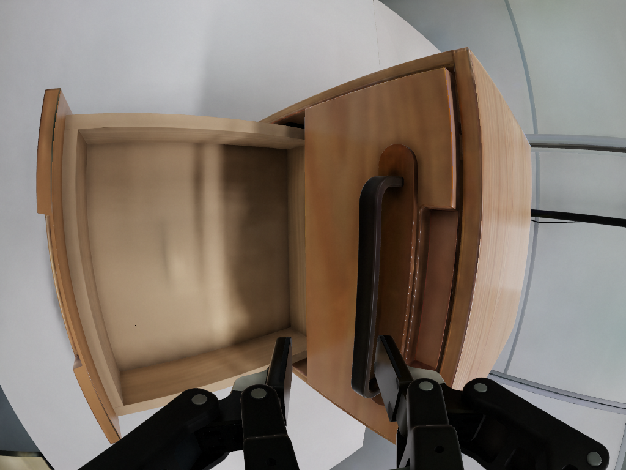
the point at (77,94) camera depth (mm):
221
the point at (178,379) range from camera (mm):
249
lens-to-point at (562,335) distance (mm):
698
